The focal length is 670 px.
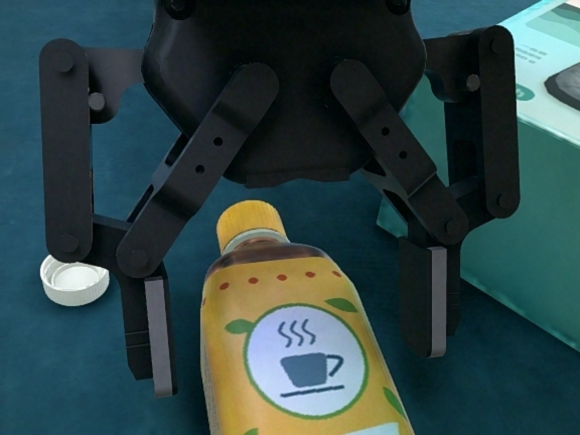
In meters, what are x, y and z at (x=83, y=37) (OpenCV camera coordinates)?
(-0.153, -0.133, 0.494)

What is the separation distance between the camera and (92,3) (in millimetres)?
540

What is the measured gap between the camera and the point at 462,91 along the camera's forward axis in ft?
0.69

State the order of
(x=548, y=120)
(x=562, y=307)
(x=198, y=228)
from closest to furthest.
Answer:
(x=548, y=120) → (x=562, y=307) → (x=198, y=228)

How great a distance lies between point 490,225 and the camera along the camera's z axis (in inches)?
12.08

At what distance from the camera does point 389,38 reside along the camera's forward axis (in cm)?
19.4

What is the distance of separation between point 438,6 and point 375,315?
0.37 m

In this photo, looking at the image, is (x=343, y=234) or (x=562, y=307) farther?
(x=343, y=234)

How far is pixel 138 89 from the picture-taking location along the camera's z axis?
1.463 ft

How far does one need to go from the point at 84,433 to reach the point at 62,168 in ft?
0.41

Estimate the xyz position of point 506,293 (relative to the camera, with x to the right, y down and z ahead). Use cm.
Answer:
(10.2, 3.6, 31.8)

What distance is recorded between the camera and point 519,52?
1.038 ft

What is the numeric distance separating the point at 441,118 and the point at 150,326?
0.17 meters

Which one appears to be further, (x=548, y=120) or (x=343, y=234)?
(x=343, y=234)

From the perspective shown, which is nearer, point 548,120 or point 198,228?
point 548,120

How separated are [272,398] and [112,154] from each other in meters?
0.23

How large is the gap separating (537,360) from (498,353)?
0.055ft

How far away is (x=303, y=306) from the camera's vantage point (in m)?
0.23

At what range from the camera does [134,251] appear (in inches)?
7.25

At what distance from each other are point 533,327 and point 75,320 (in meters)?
0.21

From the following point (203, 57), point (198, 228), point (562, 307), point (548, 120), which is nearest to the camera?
point (203, 57)

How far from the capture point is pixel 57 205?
7.01 inches

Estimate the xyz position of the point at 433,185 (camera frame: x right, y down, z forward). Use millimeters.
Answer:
(44, -10, 205)
